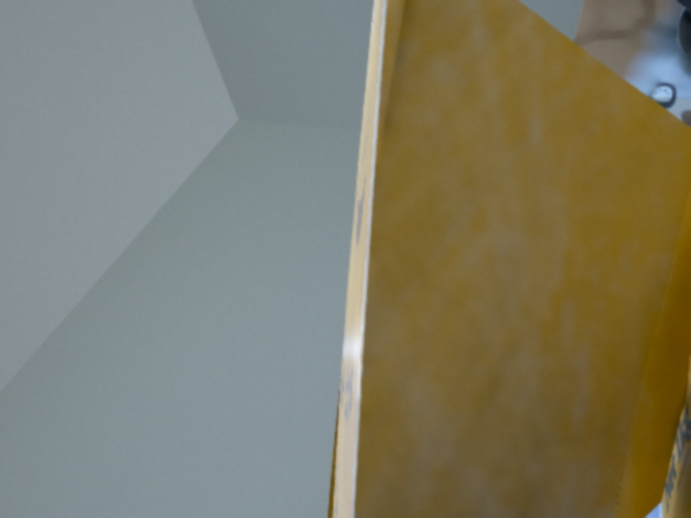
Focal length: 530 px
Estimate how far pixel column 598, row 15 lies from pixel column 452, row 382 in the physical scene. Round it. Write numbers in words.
One hundred sixty-eight centimetres.
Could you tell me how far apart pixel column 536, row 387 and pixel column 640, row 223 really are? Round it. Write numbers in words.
Seventeen centimetres.
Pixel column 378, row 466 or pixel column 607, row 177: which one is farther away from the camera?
Pixel column 607, row 177.
